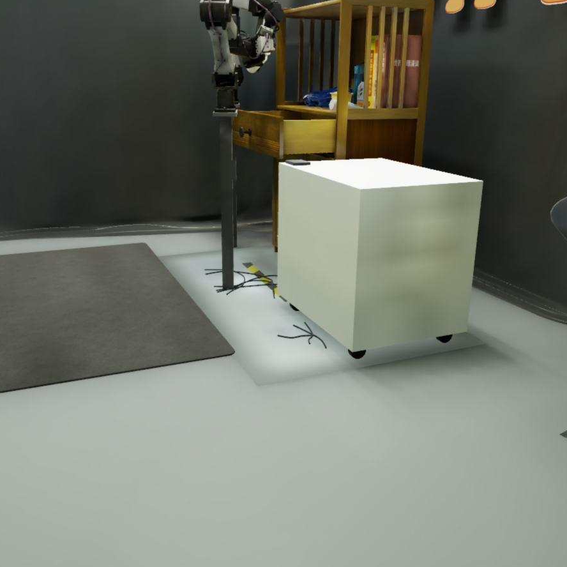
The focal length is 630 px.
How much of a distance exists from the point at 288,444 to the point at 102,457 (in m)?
0.40

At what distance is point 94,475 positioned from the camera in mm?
1285

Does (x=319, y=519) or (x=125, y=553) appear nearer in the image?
(x=125, y=553)

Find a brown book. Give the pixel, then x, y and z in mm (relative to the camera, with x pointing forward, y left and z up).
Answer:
(410,89), at (2294, -465, 714)

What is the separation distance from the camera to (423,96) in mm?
2310

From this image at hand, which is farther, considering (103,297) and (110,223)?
(110,223)

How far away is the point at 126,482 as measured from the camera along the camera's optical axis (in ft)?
4.15

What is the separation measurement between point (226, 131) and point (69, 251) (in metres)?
1.08

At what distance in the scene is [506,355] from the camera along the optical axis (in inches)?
73.18

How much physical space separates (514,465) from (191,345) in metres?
0.96

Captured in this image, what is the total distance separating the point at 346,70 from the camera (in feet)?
7.09

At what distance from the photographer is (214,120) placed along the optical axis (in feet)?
10.74

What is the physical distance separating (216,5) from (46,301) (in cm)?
116.2

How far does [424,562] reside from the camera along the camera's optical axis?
1.07 metres

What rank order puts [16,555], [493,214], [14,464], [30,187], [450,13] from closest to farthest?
1. [16,555]
2. [14,464]
3. [493,214]
4. [450,13]
5. [30,187]

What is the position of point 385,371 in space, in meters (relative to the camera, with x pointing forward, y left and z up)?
(1.749, -0.285, -0.245)

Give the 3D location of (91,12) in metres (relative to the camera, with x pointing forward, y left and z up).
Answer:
(2.976, 0.916, 1.294)

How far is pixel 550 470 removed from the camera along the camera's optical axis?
1322 millimetres
